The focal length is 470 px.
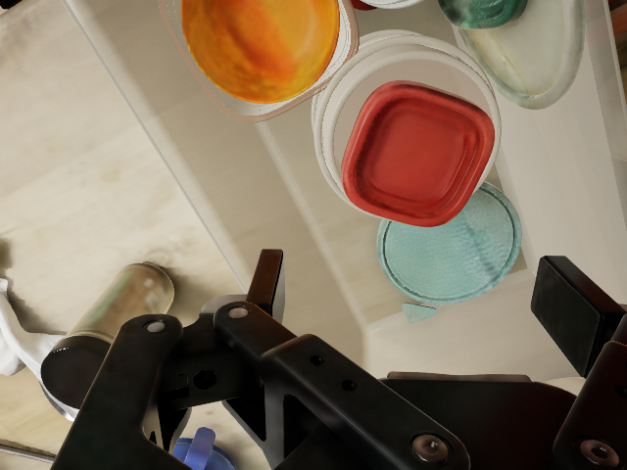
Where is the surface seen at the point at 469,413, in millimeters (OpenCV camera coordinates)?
(29, 33, 87)

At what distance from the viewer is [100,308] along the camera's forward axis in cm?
30.2

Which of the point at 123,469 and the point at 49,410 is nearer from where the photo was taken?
the point at 123,469

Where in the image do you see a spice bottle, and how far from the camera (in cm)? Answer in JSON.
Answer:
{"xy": [114, 311], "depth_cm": 30.1}

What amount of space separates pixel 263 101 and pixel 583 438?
21.7cm

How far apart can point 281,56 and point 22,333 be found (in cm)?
30.1

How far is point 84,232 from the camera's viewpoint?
0.351 metres

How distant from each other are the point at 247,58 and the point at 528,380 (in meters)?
0.226

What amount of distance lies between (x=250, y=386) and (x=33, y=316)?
348 mm

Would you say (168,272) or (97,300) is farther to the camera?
(168,272)

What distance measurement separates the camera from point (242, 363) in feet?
0.369

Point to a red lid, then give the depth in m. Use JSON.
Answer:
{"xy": [387, 163], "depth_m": 0.230}

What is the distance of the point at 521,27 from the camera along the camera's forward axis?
0.700 feet

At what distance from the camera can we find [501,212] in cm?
32.1

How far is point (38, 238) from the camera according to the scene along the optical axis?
1.164 feet

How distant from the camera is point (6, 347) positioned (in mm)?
386

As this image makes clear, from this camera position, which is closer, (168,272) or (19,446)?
(168,272)

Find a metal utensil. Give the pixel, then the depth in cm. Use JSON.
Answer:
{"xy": [3, 449], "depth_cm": 44.4}

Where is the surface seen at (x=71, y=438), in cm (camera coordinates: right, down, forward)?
(-4.0, 3.4, 7.8)

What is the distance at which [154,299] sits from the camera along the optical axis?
0.333m
